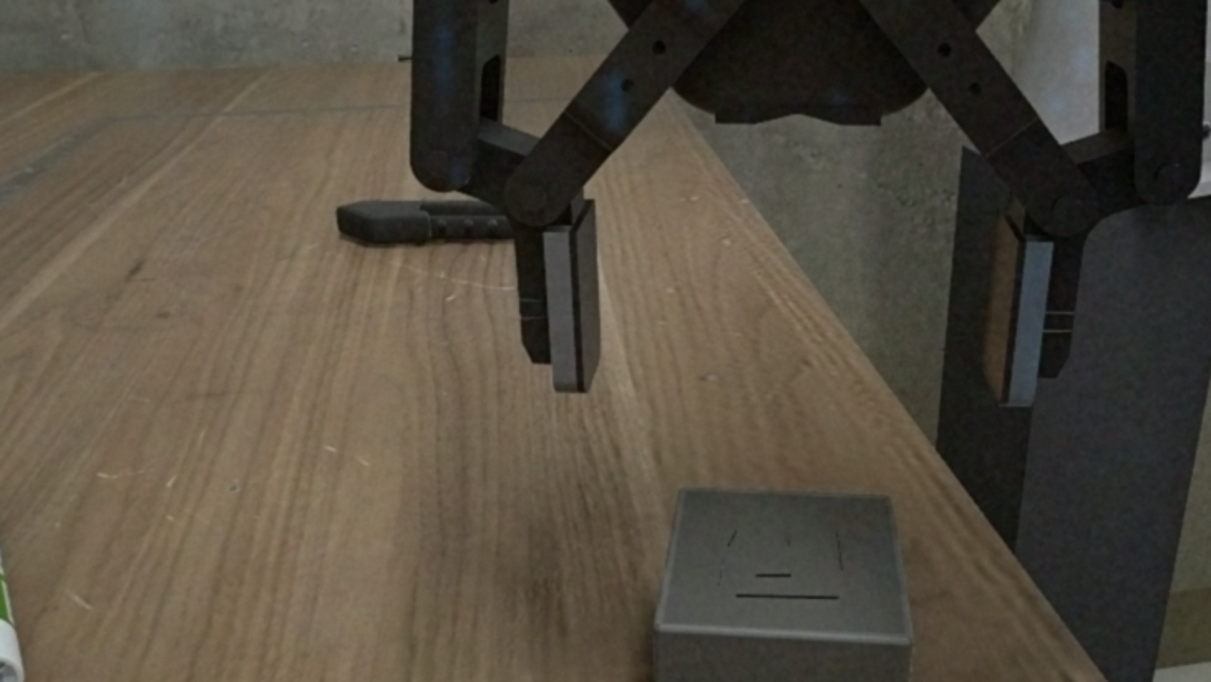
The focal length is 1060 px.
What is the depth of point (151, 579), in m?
0.32
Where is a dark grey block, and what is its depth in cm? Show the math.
Position in the image: (732, 656)
Opposite edges: (653, 655), (912, 669)
Span in the image = √((912 − 653)² + (669 − 655)²) = 259 px
Real span ≈ 5.3 cm
Depth = focal length × real span ÷ span in the image = 1060 × 5.3 ÷ 259 = 21.7 cm
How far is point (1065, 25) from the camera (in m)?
0.69
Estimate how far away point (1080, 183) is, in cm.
19.7
